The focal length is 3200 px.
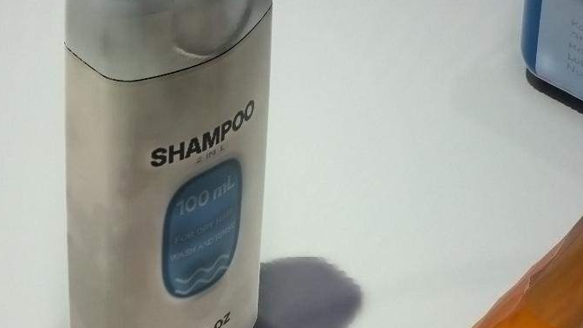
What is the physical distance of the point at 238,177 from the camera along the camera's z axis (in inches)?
26.95

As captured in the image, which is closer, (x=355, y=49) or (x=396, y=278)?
(x=396, y=278)

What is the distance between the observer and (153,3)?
63.5 centimetres

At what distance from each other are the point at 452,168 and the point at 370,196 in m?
0.023

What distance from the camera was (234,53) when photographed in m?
0.657

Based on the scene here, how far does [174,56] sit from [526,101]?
0.168m

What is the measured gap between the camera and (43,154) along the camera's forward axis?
0.772 metres

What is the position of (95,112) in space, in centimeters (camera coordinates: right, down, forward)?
(-4.0, -1.1, 65.6)

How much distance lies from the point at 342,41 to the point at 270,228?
0.235 ft

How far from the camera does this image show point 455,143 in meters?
0.780

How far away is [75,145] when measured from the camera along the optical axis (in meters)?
0.669

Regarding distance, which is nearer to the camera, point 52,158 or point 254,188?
point 254,188

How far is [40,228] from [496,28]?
0.136 m

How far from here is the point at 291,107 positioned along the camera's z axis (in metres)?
0.788

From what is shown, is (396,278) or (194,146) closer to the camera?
(194,146)

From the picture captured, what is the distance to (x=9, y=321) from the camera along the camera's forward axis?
2.394ft

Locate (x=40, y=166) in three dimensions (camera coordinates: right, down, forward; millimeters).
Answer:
(-60, 1, 769)

